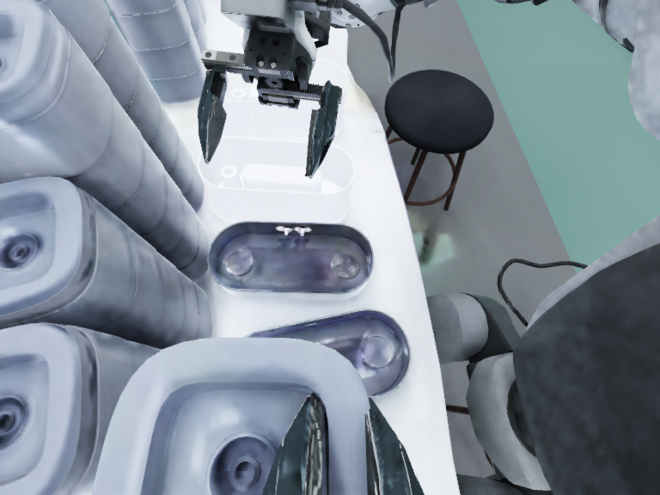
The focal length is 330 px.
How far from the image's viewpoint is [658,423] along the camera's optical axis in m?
0.123

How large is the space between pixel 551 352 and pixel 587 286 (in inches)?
2.46

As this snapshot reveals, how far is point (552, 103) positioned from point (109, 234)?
194.7 cm

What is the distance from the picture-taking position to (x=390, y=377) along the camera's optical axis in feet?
1.120

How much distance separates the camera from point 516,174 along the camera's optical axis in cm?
140.4

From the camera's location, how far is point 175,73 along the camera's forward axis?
454 mm

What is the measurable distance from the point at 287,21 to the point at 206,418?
235 mm

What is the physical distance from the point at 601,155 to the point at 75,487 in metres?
1.919

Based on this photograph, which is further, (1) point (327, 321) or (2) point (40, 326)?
(1) point (327, 321)

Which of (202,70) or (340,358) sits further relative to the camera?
(202,70)

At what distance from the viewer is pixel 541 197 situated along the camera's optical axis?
53.48 inches

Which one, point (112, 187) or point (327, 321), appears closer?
point (112, 187)

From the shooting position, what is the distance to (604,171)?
1.426 m

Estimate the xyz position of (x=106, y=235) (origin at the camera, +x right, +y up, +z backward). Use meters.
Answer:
(-0.128, 0.007, -0.192)

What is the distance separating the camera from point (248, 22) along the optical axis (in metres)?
0.230

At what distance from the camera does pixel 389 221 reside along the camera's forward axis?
42.5 centimetres

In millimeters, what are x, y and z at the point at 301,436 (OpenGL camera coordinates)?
(-8, -50, -88)
